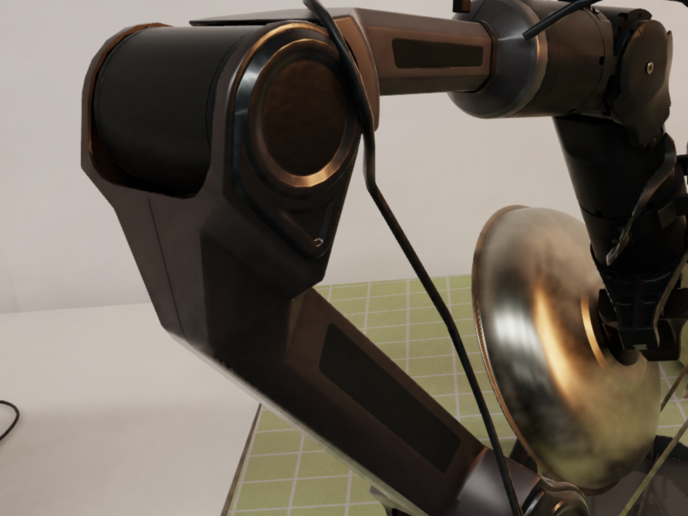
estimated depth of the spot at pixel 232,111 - 29.7 cm.
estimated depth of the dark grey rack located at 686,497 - 72.8 cm.
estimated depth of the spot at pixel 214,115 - 29.9 cm.
